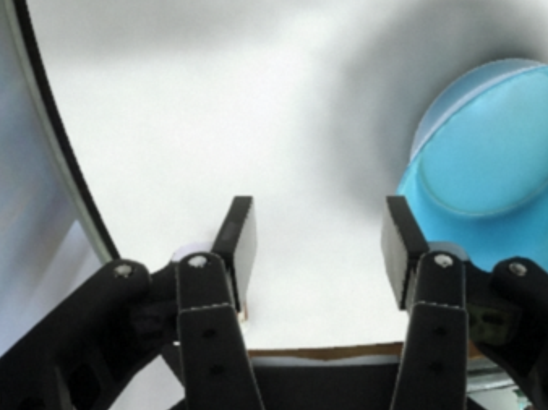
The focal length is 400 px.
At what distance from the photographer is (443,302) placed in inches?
3.15

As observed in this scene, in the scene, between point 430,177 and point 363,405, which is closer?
point 363,405

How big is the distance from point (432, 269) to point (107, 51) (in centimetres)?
22.0

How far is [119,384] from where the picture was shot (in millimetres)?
91

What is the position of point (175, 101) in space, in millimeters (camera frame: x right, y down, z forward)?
(-62, -63, 240)

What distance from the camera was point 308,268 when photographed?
329 millimetres

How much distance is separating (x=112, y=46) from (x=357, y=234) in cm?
21.7

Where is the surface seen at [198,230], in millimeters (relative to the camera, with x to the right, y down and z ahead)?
(-58, 21, 310)

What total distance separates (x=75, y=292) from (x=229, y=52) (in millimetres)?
171

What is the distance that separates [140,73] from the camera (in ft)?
0.753

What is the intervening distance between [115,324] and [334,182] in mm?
195

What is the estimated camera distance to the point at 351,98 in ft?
0.760

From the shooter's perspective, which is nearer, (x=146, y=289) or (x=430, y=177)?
(x=146, y=289)

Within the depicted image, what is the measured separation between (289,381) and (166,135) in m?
0.216

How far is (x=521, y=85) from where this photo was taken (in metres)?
0.211

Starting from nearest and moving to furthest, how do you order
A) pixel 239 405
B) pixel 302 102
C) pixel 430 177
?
pixel 239 405
pixel 302 102
pixel 430 177

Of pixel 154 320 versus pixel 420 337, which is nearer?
pixel 420 337

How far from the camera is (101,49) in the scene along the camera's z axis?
220 millimetres

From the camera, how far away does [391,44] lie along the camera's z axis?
0.682 feet

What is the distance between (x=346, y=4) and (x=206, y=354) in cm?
19.2

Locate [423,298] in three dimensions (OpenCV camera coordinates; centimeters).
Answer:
(3.2, 2.1, 8.2)

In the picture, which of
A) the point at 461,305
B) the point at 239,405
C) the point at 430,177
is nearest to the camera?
the point at 239,405

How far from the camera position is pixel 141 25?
8.26 inches
